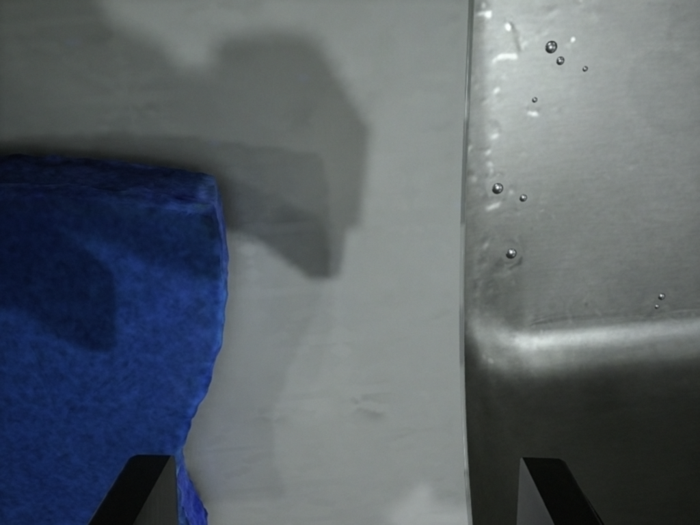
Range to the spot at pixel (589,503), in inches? Looks like 4.1 in.
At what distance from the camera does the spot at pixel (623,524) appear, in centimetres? Depth: 39.1 cm.
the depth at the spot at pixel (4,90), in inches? The depth is 6.7 in.
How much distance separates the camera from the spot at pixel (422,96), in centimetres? Its depth is about 17.7 cm.
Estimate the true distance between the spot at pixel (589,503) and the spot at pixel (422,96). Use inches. I get 4.2 in.
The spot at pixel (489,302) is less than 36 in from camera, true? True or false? true
